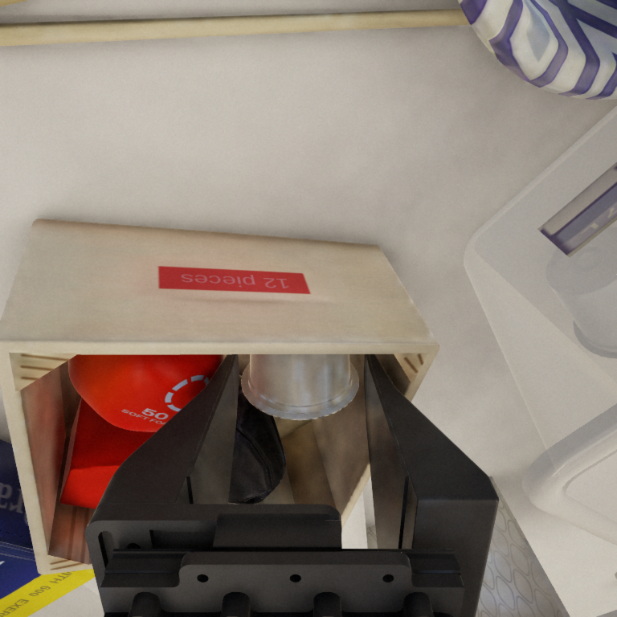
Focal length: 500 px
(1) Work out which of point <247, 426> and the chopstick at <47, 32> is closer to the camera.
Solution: the chopstick at <47, 32>
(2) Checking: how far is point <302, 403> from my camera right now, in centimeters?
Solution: around 19.1 centimeters
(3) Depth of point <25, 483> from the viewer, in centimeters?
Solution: around 16.4 centimeters
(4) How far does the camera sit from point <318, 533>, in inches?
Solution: around 4.5 inches
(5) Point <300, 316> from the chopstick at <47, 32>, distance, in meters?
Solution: around 0.106 meters
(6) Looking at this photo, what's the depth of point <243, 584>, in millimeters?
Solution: around 109 millimeters
